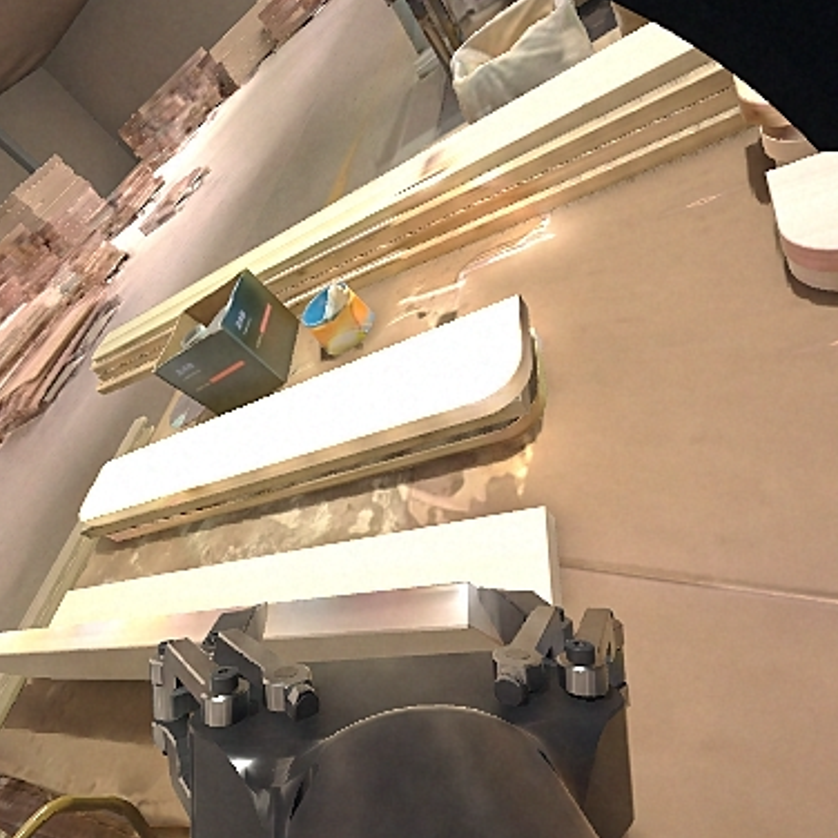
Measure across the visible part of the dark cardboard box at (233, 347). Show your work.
Actual size ≈ 18.2 cm
Opposite edges: (187, 394), (280, 301)
Size in the image = √((280 - 187)² + (394 - 301)²) = 132 px
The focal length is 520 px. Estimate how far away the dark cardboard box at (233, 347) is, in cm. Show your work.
Depth = focal length · actual size / size in the image = 520 · 18.2 / 132 = 71.7 cm
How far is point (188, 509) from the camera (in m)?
0.59
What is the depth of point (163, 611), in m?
0.51
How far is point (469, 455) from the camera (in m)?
0.42
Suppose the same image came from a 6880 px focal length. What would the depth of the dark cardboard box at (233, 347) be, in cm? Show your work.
Depth = focal length · actual size / size in the image = 6880 · 18.2 / 132 = 948.6 cm
